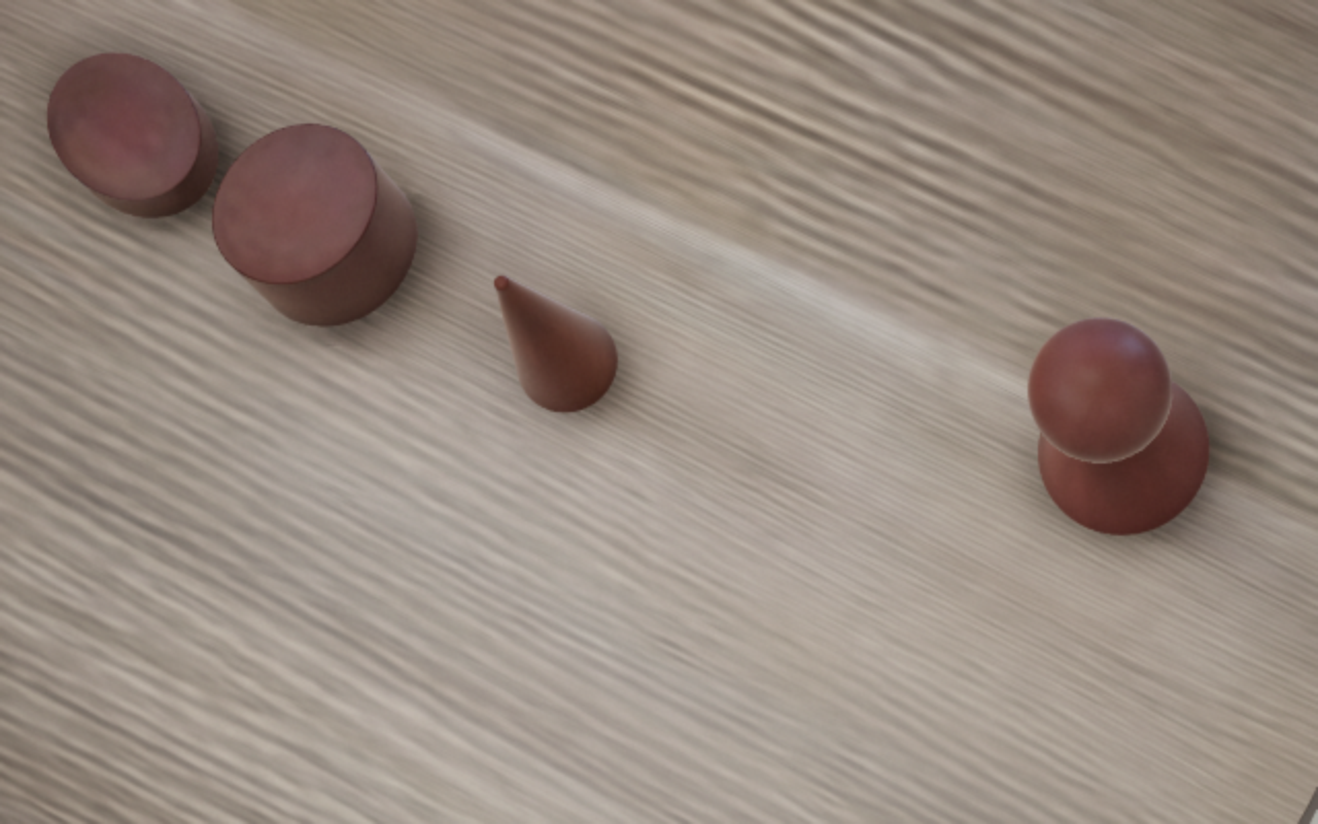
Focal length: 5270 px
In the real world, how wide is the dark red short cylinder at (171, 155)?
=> About 0.04 m.
